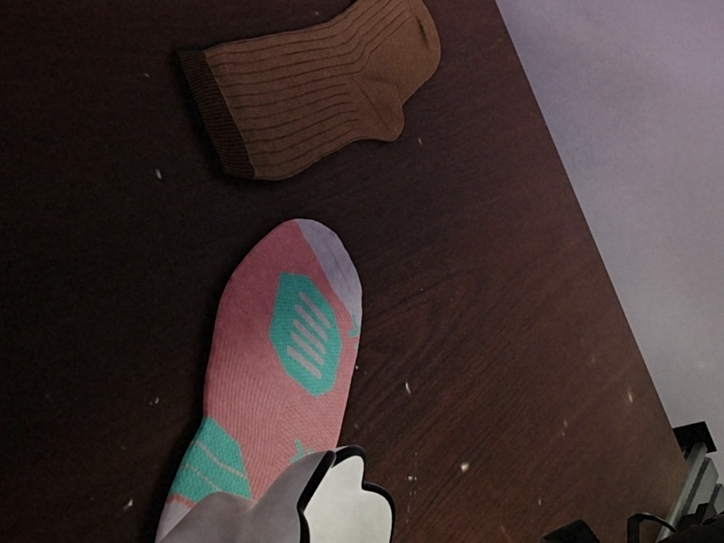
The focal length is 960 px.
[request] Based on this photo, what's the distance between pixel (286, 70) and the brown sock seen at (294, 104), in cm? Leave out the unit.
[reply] 2.1
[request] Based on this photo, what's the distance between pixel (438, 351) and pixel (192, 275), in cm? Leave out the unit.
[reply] 21.1
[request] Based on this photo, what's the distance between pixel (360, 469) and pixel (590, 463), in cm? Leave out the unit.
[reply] 54.2
